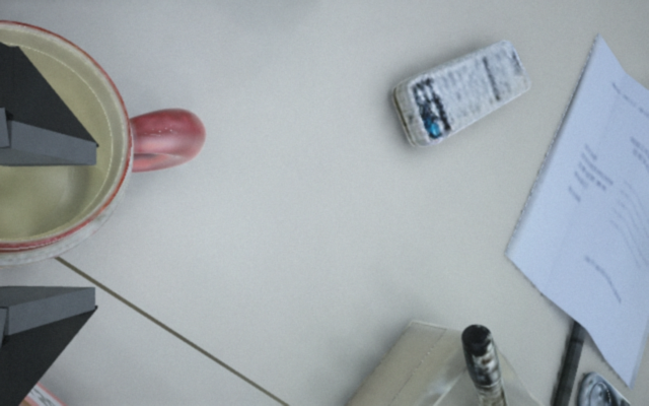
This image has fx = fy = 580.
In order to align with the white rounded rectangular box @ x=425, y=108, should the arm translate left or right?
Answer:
right
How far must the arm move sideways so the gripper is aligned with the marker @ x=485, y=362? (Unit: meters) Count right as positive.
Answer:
+0.147
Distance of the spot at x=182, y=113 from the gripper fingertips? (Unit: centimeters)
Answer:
10.9
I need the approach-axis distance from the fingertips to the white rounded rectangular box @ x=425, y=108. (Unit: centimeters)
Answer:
26.3
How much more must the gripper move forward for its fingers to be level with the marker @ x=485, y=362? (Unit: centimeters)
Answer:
18.6
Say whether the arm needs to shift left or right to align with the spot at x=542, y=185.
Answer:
right
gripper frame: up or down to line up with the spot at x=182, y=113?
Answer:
up
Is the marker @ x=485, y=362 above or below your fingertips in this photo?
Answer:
below
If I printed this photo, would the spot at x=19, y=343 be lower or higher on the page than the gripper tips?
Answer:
lower
